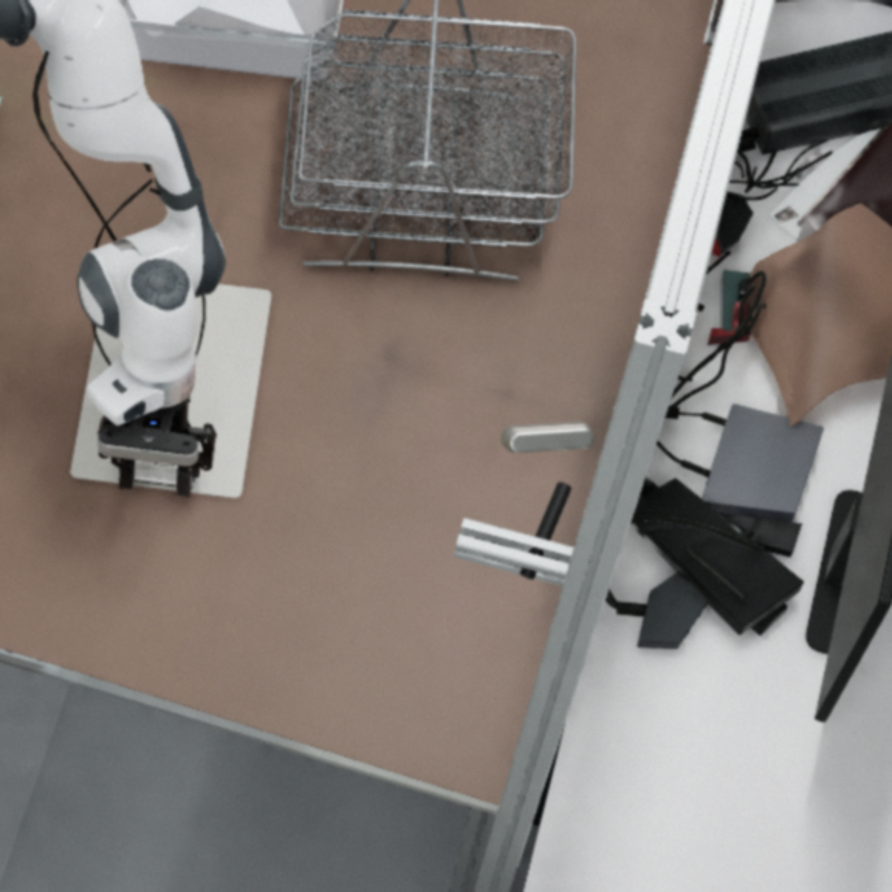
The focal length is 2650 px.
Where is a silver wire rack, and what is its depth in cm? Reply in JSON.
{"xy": [423, 70], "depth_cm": 352.9}
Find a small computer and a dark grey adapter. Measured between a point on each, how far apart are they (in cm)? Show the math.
Small computer: at (765, 446), depth: about 333.3 cm
Dark grey adapter: at (672, 612), depth: about 325.5 cm
Offset across the image: about 24.3 cm
Depth offset = 333.3 - 325.5 = 7.8 cm
Total distance = sqrt(offset across the image^2 + depth offset^2) = sqrt(24.3^2 + 7.8^2) = 25.5 cm
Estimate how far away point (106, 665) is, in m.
3.26
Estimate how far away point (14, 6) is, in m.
2.96
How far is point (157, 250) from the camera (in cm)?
315.6
